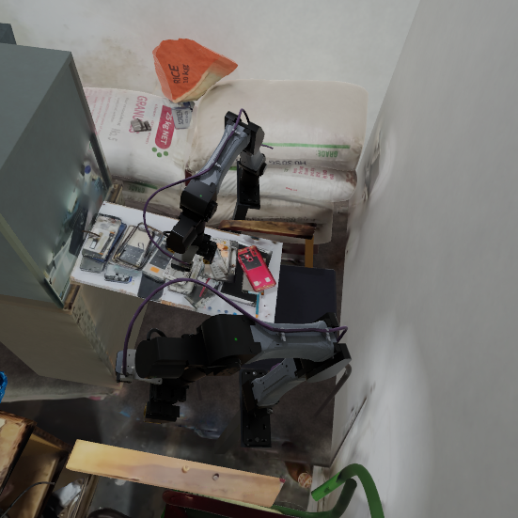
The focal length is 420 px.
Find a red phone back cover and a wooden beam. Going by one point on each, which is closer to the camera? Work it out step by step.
Red phone back cover: at (258, 267), depth ≈ 133.1 cm
Wooden beam: at (160, 477), depth ≈ 102.0 cm
Depths: 102.0 < 133.1
Closer to the camera: wooden beam
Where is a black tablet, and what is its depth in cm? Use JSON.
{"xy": [227, 290], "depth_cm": 127.8}
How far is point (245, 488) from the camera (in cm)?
101.3
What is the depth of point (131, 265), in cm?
125.6
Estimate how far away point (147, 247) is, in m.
1.296
